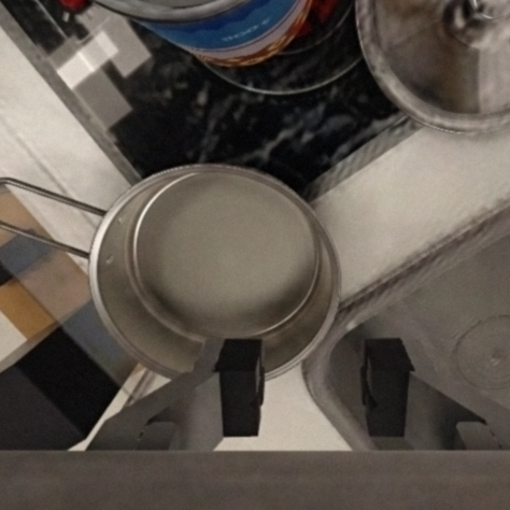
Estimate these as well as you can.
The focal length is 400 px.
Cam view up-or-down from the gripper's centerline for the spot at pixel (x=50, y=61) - Up.
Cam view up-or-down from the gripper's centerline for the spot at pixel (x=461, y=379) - Down.
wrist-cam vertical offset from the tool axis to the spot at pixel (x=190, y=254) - 5 mm up.
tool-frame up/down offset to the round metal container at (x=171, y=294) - 15 mm down.
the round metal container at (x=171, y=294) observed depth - 186 mm.
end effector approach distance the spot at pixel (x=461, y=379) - 145 mm.
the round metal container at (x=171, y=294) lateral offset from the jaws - 64 mm to the left.
